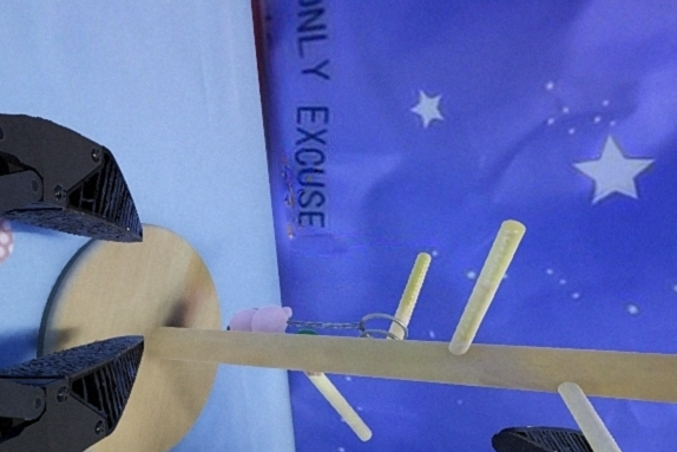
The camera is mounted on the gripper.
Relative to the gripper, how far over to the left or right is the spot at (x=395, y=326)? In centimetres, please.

About 12.2 centimetres right.

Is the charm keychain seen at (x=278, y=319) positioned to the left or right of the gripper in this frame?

Right for the charm keychain seen at (x=278, y=319).

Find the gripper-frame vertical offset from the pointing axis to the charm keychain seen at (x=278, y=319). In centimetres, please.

Move the gripper 1.8 centimetres down.

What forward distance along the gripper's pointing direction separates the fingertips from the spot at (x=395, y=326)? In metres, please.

0.037 metres more.

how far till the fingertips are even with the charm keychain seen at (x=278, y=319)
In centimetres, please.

It's 5.4 centimetres.

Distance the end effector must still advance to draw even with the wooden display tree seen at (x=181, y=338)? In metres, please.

That'd be 0.049 metres.

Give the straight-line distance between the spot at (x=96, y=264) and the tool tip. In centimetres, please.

Looks like 3.7 centimetres.

